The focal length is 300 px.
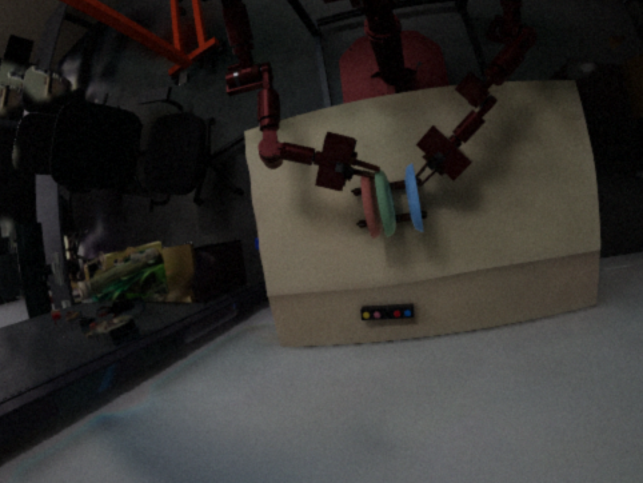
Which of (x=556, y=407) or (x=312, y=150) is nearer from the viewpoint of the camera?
(x=556, y=407)

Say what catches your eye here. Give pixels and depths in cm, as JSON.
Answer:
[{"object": "black box", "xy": [402, 308], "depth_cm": 90.4}, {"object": "green plate", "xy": [387, 214], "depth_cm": 74.1}, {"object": "blue plate", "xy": [411, 203], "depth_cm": 71.8}]

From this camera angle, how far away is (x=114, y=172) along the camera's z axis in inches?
55.88

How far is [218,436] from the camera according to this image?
0.58 meters

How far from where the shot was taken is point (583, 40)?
3.739 ft

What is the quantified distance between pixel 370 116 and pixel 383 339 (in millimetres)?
739

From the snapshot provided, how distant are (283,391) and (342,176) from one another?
1.990ft

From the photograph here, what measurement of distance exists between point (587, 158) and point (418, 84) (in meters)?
0.93

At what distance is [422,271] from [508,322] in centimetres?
35.0

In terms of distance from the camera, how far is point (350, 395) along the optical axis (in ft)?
2.28

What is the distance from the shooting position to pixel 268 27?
1802mm

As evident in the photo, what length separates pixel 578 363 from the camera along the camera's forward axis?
0.50 m

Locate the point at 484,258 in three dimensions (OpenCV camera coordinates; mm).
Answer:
(506, 51, 845)

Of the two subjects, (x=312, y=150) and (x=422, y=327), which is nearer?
(x=312, y=150)

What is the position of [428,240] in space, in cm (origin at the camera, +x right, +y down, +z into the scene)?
(33.1, -0.2, 89.6)

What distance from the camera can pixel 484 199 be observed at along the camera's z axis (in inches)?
32.61

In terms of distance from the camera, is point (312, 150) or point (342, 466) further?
point (312, 150)

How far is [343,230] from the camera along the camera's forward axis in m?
0.98
